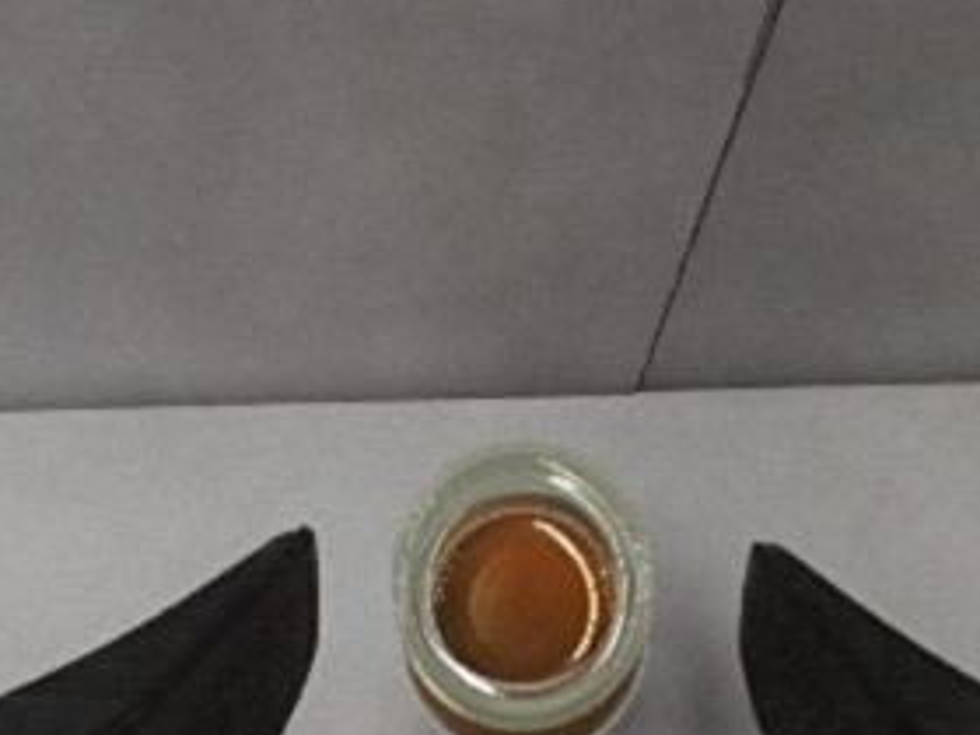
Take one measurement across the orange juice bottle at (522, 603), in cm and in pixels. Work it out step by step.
Physical span ≈ 3.6 cm
Opposite edges: (392, 603), (650, 603)
Span in pixels = 650 - 392 = 258 px
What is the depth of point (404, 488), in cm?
28.7
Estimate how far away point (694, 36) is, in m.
0.147
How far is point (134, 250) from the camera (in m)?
0.208
